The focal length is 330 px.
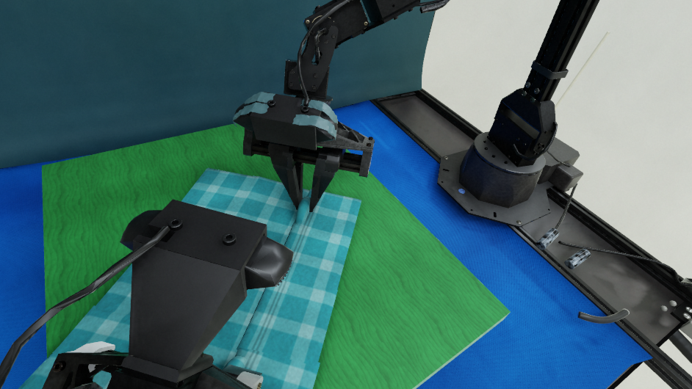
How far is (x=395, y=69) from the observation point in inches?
33.60

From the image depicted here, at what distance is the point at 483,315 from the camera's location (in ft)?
1.211

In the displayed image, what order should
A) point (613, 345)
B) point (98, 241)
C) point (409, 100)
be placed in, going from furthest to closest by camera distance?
point (409, 100) > point (613, 345) > point (98, 241)

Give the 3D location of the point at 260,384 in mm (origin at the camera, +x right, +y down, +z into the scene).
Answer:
(-54, 120, 212)

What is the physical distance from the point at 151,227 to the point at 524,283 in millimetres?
516

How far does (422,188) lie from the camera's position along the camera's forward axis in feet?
2.120

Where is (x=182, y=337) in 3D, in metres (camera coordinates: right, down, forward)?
(-0.077, 0.067, 0.158)

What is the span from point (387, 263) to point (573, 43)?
0.384 m

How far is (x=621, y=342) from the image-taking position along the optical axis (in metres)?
0.444

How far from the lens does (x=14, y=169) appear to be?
578 millimetres

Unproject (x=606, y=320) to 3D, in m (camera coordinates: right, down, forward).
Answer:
(0.347, 0.167, 0.440)

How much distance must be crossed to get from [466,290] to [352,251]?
14.1cm

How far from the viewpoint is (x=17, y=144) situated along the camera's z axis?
56.5 cm

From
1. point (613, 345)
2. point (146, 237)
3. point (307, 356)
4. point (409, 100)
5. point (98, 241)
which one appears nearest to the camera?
point (146, 237)

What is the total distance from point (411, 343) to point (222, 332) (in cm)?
18.6

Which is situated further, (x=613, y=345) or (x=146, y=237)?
(x=613, y=345)

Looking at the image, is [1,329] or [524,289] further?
[524,289]

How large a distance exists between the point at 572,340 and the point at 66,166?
0.742 meters

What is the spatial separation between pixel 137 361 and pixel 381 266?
28.3cm

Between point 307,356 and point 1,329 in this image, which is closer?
point 307,356

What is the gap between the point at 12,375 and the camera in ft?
1.187

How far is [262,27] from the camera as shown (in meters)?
0.643

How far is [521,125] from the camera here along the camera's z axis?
1.759 feet
